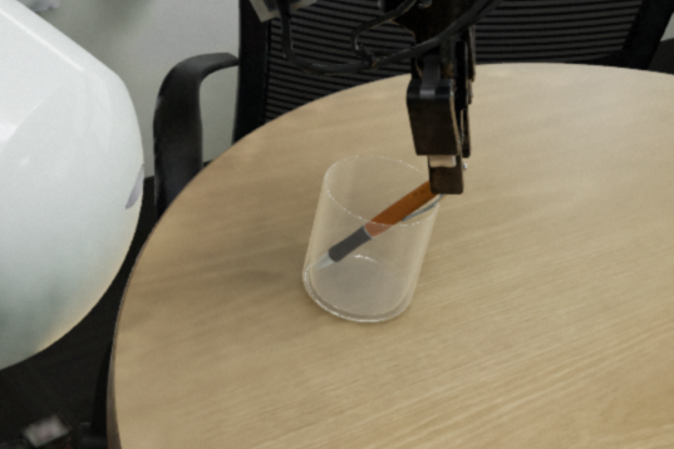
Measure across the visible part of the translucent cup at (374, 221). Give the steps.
Physical size: about 11.8 cm
Edges: (352, 320), (389, 158)
Size in pixels = sqrt((389 - 352)^2 + (320 - 158)^2) = 166 px
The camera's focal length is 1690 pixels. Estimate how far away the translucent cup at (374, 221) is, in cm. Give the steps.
Depth = focal length * physical size / size in pixels = 1690 * 11.8 / 166 = 120.1 cm
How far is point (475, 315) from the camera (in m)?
1.212
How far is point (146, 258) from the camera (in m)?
1.198
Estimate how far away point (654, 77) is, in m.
1.521
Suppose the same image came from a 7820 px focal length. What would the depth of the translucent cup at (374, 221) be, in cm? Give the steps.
Depth = focal length * physical size / size in pixels = 7820 * 11.8 / 166 = 555.9 cm
